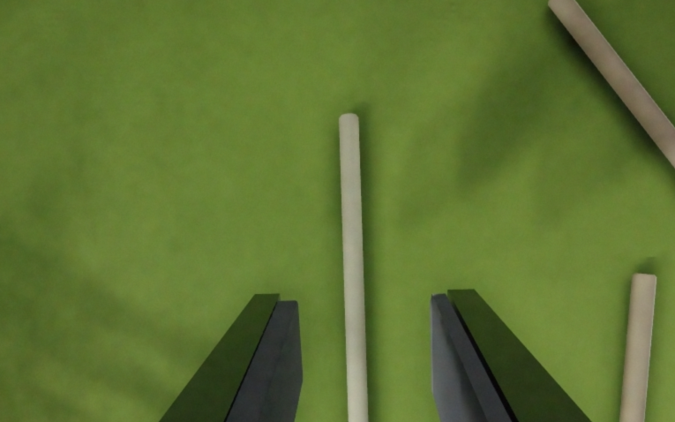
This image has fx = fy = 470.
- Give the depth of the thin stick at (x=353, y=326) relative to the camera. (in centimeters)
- 9.8 cm
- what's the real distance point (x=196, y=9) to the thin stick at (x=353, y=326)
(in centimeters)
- 8.0 cm
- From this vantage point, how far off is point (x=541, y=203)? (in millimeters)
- 102 mm
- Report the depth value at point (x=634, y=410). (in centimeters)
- 9.4 cm
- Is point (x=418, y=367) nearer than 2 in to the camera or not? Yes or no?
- no
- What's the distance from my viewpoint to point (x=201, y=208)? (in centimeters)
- 10.5 cm
